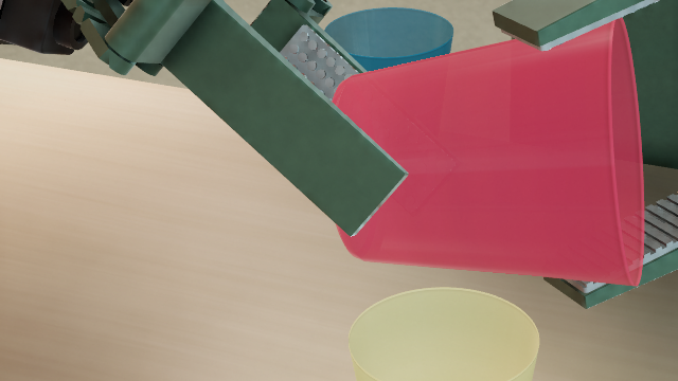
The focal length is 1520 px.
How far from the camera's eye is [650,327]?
0.766 meters

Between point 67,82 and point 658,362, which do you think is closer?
point 658,362

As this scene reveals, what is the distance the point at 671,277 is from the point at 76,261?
32.4 cm

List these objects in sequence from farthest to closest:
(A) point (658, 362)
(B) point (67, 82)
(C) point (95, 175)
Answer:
(B) point (67, 82), (C) point (95, 175), (A) point (658, 362)

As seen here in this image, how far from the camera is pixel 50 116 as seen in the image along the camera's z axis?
101.4cm

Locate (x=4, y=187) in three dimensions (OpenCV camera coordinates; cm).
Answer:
(-20.3, -0.2, 92.7)

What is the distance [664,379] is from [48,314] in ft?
1.039

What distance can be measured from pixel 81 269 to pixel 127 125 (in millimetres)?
182

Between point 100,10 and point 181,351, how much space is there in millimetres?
347

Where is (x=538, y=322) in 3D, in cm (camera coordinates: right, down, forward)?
(10.1, 6.7, 77.4)

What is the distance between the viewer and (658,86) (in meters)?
0.940

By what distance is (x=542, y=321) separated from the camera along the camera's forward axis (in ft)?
2.543

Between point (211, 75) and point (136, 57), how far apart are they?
0.024 meters

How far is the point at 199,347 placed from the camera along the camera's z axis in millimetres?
766

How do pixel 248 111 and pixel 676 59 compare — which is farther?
pixel 676 59

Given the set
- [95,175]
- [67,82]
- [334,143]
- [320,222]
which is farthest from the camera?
[67,82]

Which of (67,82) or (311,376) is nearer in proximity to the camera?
(311,376)

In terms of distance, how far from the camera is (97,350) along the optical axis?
76.7 centimetres

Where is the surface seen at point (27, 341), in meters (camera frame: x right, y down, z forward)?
(-0.159, 0.077, 0.777)

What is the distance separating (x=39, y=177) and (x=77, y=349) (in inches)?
7.79

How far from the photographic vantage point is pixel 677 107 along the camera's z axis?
3.094 ft

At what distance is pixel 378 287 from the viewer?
810 mm

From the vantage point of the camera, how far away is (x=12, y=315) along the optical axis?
799 millimetres
